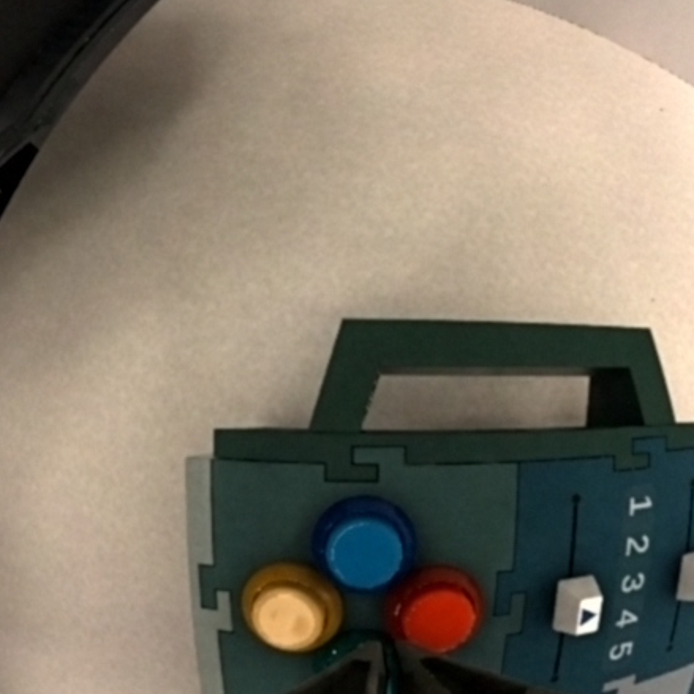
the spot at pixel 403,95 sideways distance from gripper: 0.02 meters to the right
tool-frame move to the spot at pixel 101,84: 0.22 meters to the left, 0.33 meters up and 0.11 meters forward
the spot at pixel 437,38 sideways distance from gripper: 0.05 meters to the right
